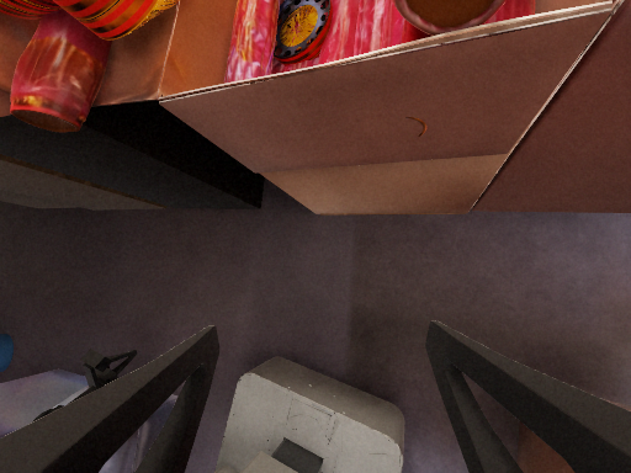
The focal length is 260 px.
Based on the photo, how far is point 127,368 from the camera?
51.40 inches

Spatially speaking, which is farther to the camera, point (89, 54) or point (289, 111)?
point (89, 54)

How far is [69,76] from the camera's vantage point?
16.24 inches

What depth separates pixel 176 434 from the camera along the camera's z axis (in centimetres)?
8.6

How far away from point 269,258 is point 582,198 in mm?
1023

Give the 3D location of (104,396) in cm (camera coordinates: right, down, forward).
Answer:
(-5.0, 3.8, 6.2)

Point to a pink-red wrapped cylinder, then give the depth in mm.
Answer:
(59, 52), 413 mm

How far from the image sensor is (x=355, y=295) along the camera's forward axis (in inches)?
38.76

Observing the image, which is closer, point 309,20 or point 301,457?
point 309,20

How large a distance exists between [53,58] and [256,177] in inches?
29.77

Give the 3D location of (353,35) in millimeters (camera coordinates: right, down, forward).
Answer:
(76, -408, 531)

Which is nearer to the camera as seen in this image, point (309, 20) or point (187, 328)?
point (309, 20)

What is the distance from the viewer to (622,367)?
71.2 centimetres

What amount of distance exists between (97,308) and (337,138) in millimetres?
1684

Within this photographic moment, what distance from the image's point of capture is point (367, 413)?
736mm

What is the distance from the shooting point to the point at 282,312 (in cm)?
107.3

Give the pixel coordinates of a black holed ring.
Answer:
(312, 46)

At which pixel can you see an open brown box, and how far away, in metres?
[345, 138], 0.452 metres

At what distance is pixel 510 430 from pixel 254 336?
2.970 ft

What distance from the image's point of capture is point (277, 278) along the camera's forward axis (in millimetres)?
1104
